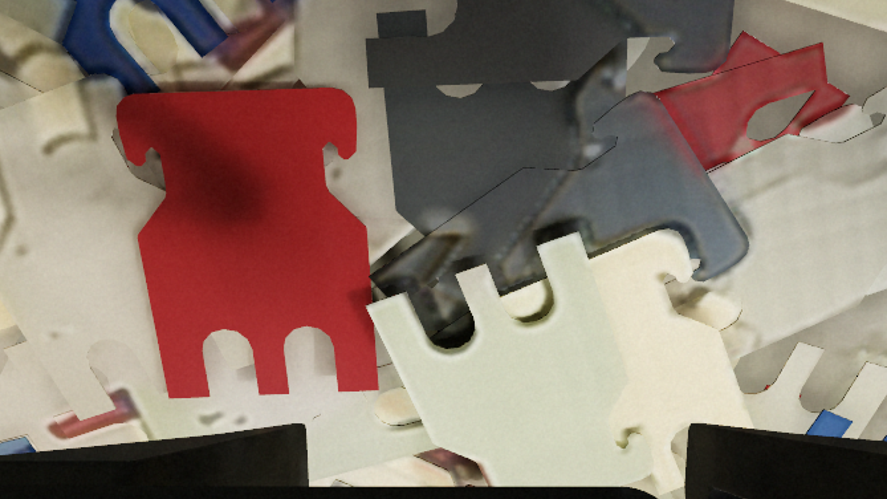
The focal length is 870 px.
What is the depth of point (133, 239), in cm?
21.1
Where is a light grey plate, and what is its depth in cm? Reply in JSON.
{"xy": [86, 283], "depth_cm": 21.5}
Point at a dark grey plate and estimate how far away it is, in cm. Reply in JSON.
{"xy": [513, 126], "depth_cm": 20.1}
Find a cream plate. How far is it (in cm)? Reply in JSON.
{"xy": [687, 372], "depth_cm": 23.1}
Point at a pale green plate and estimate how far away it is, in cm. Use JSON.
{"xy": [553, 434], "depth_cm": 23.5}
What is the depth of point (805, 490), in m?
0.11
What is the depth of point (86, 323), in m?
0.22
